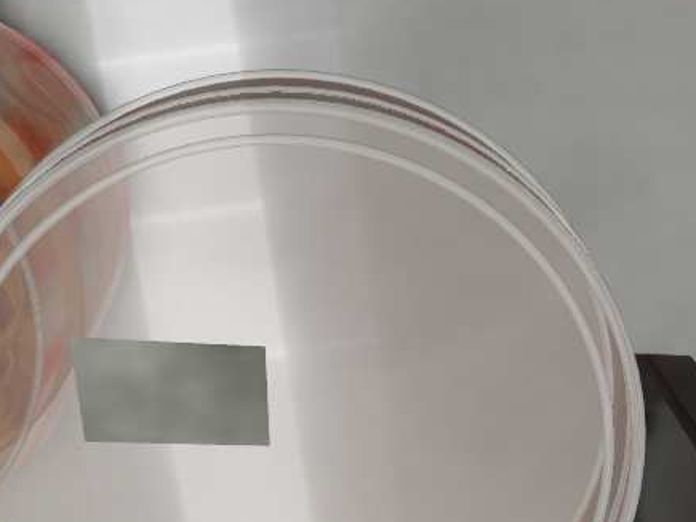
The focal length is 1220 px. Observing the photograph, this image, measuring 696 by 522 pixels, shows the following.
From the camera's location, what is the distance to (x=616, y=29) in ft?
0.732

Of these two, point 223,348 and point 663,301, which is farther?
point 663,301

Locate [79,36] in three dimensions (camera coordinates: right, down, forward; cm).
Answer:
(-4.9, -4.1, 22.1)

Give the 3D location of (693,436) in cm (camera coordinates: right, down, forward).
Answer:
(3.4, 1.7, 12.3)

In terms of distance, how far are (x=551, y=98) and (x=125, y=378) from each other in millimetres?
121

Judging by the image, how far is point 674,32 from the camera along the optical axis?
22.4 centimetres

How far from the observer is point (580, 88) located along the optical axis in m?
0.226

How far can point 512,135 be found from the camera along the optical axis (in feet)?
0.750

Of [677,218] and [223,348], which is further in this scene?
[677,218]

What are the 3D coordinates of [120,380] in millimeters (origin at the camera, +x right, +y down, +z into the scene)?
(-25, 13, 132)

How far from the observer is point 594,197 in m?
0.233

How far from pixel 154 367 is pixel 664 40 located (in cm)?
13.2

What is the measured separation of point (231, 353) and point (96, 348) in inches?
0.57

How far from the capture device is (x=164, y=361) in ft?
0.431

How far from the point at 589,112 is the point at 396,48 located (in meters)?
0.038

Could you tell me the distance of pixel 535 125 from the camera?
228 millimetres

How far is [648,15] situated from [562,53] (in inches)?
0.66

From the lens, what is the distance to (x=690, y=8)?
0.730 ft

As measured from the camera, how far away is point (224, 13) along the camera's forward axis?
221 mm

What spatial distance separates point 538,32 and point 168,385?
0.119 m
